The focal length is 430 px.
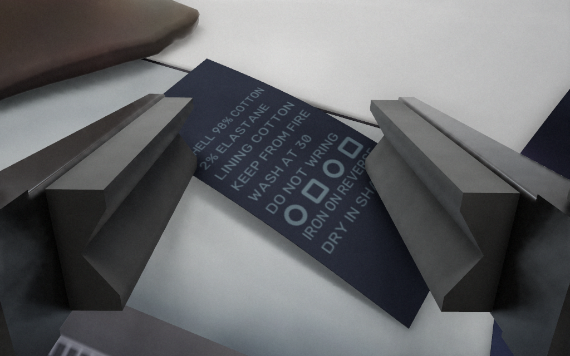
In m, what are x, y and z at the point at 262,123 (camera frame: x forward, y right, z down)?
(0.126, -0.007, -0.016)

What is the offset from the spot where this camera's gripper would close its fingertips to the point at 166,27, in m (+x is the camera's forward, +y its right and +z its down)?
(0.029, -0.040, -0.039)

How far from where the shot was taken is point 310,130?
0.408 feet

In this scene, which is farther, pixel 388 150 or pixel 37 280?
pixel 388 150

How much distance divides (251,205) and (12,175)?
6.1 cm

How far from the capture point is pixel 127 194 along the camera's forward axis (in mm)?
74

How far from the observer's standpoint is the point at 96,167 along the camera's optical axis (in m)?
0.062

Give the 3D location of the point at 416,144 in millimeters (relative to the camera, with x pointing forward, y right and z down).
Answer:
(75, 23, -6)

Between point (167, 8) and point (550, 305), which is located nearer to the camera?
point (550, 305)

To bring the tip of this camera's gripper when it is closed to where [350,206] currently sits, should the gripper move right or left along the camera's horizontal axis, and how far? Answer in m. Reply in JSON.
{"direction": "right", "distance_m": 0.018}

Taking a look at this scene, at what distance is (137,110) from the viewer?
0.093 metres

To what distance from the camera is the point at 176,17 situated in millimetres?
151

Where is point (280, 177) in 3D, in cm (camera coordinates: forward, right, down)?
(11.5, -0.1, 0.0)

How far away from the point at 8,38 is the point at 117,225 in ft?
0.347

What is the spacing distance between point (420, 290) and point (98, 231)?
7.6cm

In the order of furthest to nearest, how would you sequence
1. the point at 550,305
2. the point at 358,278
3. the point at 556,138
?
the point at 556,138
the point at 358,278
the point at 550,305

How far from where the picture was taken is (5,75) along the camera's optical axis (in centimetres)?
13.4

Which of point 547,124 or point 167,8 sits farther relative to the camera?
point 167,8

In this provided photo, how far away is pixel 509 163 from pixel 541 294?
2.1 centimetres

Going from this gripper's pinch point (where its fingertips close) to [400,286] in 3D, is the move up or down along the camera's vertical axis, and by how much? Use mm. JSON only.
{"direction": "down", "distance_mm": 39}

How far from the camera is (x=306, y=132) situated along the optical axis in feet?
0.407

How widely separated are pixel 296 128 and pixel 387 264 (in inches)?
1.82

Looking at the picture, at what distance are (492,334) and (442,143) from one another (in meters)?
0.052

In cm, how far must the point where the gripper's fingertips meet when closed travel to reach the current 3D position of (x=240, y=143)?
1.3

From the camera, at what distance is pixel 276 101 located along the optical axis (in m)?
0.131

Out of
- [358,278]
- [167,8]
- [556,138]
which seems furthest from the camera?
[167,8]

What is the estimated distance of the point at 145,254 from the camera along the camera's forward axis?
72 mm
